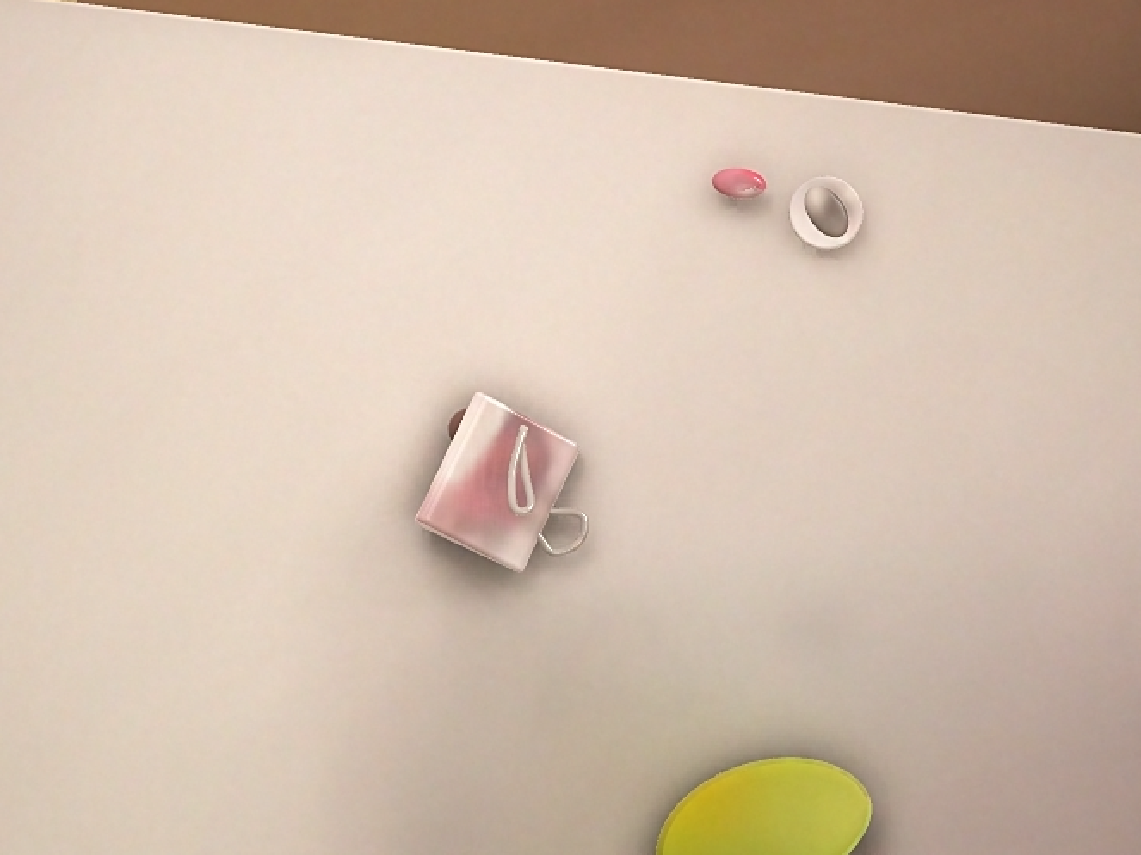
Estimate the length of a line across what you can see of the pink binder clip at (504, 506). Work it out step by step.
Physical span: about 3.2 cm
Opposite edges: (482, 555), (543, 425)
Span in pixels = sqrt((543 - 482)^2 + (555 - 425)^2) = 144 px
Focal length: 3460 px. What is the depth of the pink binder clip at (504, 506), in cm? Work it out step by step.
Distance = focal length * physical span / span in pixels = 3460 * 3.2 / 144 = 76.9 cm
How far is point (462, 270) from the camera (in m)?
0.790
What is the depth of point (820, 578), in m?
0.782
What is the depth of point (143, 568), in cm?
78.2
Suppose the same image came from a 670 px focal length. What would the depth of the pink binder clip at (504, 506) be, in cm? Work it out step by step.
Distance = focal length * physical span / span in pixels = 670 * 3.2 / 144 = 14.9 cm
